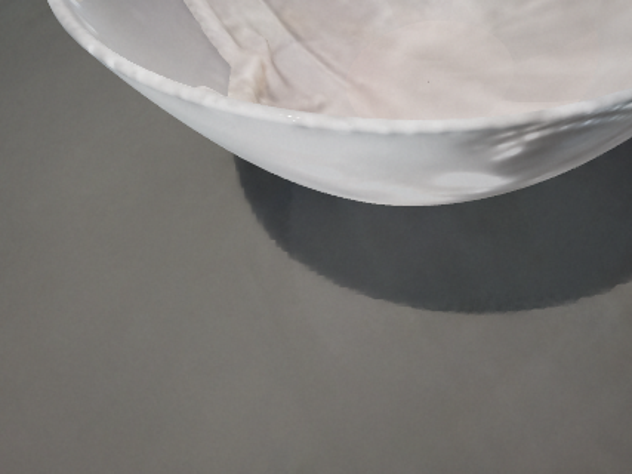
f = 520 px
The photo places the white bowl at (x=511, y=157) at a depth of 16.6 centimetres.
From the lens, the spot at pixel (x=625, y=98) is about 14.9 centimetres away.
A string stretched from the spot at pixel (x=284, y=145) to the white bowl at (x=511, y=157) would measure 7.3 centimetres.
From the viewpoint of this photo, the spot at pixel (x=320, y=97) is 30.9 centimetres away.
